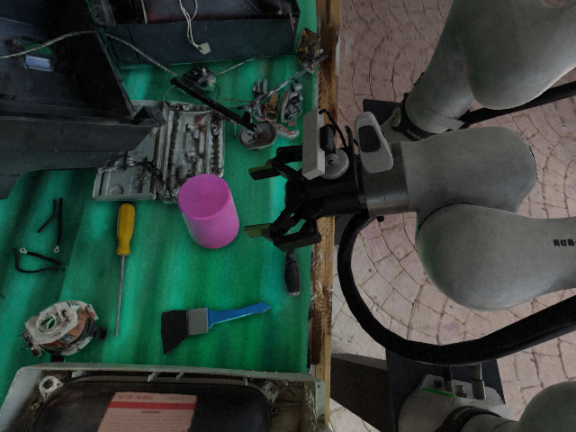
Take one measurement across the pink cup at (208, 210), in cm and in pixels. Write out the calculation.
Real size ~ 9.2 cm
Endpoints: (184, 219), (233, 202)
Apparent size = sqrt((233 - 184)**2 + (219 - 202)**2) = 52 px
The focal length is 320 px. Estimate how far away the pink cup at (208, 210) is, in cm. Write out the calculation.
Distance from the camera = focal length * real size / apparent size = 320 * 9.2 / 52 = 56.6 cm
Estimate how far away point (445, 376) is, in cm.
58.5
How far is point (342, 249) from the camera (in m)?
0.451
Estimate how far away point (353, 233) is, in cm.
43.8
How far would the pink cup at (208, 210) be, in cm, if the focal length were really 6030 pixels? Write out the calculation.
Distance from the camera = focal length * real size / apparent size = 6030 * 9.2 / 52 = 1066.8 cm
